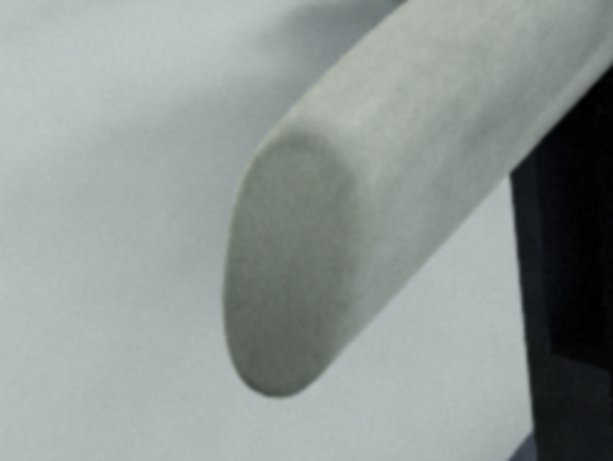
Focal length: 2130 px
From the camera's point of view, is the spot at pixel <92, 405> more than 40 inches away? no
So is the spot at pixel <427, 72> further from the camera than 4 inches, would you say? yes
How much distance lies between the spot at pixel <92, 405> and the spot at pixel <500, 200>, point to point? I'd say 4.2 inches.
